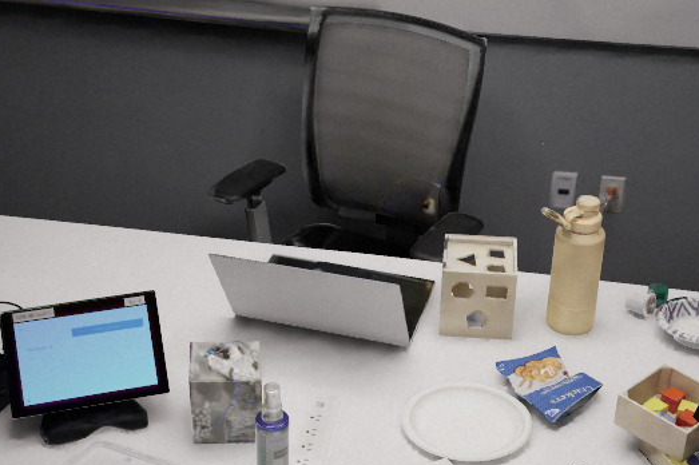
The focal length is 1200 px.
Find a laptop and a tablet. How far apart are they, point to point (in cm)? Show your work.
Laptop: pixel (336, 312), depth ~ 215.7 cm
Tablet: pixel (72, 356), depth ~ 195.3 cm
Offset in the image plane ~ 43.1 cm
Depth offset = 215.7 - 195.3 = 20.4 cm
Distance = sqrt(offset in the image plane**2 + depth offset**2) = sqrt(43.1**2 + 20.4**2) = 47.7 cm
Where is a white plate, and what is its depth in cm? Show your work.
Position in the image: (489, 424)
Edge pixels: (401, 421), (532, 421)
Span in pixels = 532 - 401 = 131 px
True span ~ 21.9 cm
Distance = focal length * true span / span in pixels = 1200 * 21.9 / 131 = 200.6 cm
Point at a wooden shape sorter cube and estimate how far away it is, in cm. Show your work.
Position in the image: (493, 303)
Edge pixels: (441, 284), (515, 288)
Span in pixels = sqrt((515 - 441)**2 + (288 - 284)**2) = 74 px
True span ~ 13.5 cm
Distance = focal length * true span / span in pixels = 1200 * 13.5 / 74 = 218.9 cm
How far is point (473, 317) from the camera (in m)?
2.289
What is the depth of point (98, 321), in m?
1.971
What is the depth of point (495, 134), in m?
3.397
